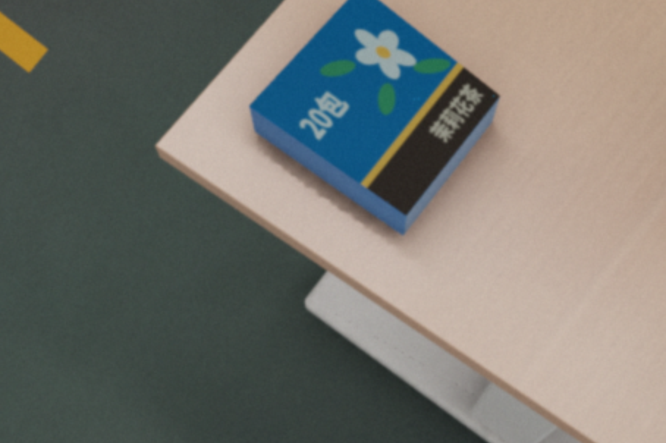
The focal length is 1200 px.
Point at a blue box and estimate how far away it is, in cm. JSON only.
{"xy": [398, 132], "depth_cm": 86.2}
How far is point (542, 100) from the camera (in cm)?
92.5
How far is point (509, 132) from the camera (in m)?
0.918
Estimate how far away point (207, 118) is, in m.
0.920
